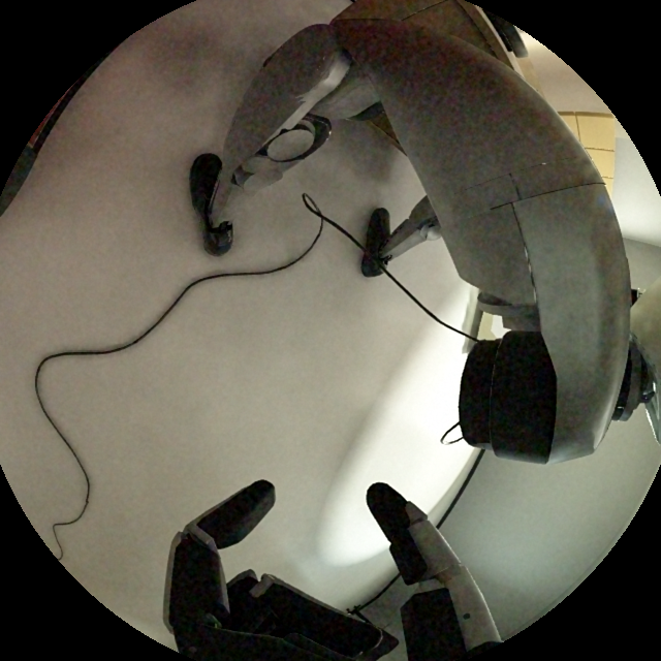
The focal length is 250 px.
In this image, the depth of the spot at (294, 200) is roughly 49 cm.
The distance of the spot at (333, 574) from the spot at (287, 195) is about 214 cm.
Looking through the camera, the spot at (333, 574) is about 113 cm away.
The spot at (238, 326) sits 48 cm from the camera.
